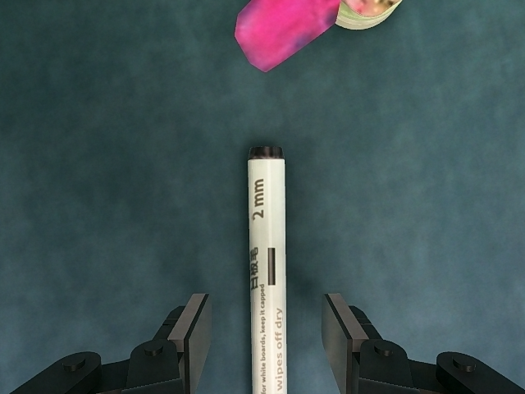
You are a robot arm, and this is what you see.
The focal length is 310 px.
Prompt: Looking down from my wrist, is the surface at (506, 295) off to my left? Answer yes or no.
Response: no

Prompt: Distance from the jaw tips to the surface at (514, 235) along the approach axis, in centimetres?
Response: Something like 2.1 centimetres.

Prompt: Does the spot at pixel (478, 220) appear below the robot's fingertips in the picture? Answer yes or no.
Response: No.

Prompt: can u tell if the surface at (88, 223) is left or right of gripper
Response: left

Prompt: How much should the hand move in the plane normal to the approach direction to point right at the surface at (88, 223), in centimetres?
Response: The gripper should go 8.4 centimetres left and 3.5 centimetres up.

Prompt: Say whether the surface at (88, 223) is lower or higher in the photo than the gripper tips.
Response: In the photo, the surface at (88, 223) appears higher than the gripper tips.

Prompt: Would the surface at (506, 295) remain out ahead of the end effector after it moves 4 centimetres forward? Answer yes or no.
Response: no

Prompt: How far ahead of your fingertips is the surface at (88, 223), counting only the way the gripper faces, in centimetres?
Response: Roughly 2.4 centimetres.

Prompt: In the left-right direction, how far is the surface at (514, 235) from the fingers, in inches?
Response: Roughly 4.5 inches right for the surface at (514, 235).

